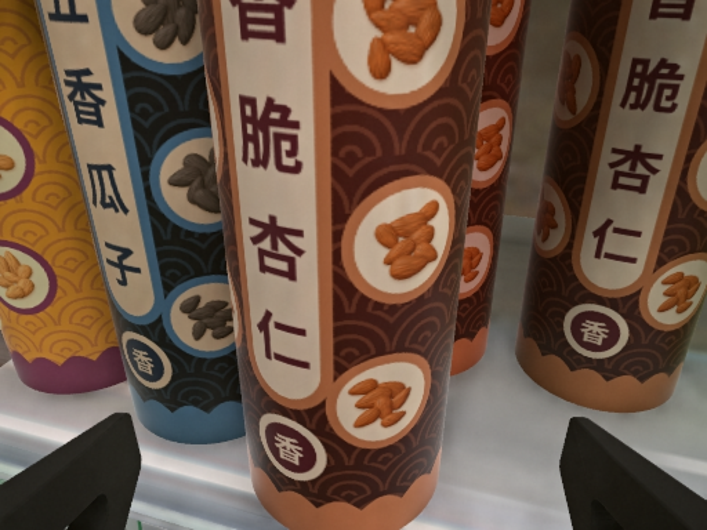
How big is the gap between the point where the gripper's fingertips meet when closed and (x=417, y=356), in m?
0.04

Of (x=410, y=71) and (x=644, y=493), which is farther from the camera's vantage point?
(x=410, y=71)

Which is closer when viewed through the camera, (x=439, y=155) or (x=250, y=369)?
(x=439, y=155)

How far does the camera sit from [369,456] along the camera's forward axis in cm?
15.6

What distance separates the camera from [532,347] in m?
0.24

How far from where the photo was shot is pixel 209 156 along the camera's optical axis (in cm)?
16.1

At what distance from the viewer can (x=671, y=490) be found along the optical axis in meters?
0.08

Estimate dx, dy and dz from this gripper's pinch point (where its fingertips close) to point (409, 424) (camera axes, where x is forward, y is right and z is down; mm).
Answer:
(46, 16, 10)

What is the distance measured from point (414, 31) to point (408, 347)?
0.246ft

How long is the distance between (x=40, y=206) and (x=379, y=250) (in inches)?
5.36

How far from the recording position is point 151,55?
0.14 m

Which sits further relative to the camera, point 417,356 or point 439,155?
point 417,356

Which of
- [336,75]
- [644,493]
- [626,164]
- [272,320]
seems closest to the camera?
[644,493]

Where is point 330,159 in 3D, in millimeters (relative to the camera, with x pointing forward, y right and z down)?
(115, -5, -22)

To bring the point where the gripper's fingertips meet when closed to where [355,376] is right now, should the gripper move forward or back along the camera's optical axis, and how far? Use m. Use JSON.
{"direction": "forward", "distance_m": 0.031}

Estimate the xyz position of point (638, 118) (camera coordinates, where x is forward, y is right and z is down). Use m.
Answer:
(0.174, 0.089, -0.046)

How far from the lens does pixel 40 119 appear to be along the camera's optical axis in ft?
0.61

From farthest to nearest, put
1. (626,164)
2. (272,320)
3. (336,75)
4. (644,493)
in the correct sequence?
(626,164) > (272,320) > (336,75) > (644,493)

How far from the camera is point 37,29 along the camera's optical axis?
0.577 ft

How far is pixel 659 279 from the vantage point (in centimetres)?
19.5

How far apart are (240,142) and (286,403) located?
7.1 cm

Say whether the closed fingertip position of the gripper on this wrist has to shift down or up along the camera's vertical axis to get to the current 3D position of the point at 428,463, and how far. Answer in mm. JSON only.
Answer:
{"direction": "down", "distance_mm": 27}

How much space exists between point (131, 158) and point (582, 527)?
142 mm

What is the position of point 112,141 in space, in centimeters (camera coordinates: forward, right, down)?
(15.6, -6.8, -3.5)

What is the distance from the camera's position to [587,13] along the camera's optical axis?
0.585ft

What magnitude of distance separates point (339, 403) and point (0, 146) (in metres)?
0.14
